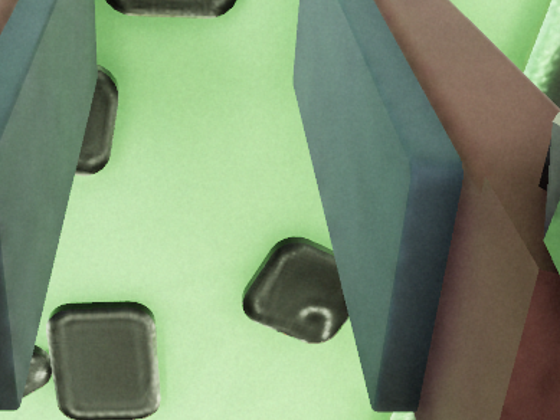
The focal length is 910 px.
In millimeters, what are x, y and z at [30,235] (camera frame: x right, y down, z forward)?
(-18, 2, 63)

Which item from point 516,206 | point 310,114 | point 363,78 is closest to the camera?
point 516,206

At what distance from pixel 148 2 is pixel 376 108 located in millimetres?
56

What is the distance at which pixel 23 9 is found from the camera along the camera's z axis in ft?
0.236

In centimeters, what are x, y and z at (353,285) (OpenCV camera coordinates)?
(0.6, 0.6, 7.0)

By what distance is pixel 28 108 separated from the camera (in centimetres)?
6.2

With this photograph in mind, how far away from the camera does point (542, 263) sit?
0.138 feet

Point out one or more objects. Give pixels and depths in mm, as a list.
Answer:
- small keycap [288, 292]: 135 mm

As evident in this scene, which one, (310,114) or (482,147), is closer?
(482,147)

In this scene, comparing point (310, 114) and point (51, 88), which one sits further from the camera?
point (310, 114)

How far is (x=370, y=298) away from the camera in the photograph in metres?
0.064

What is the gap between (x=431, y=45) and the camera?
68 millimetres

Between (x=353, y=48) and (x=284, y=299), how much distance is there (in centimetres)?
6.9

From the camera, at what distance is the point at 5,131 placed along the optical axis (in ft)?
0.176

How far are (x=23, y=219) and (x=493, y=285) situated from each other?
0.031 m

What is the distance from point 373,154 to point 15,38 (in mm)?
28

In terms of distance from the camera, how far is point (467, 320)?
0.052 m

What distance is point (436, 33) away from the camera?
0.230 feet
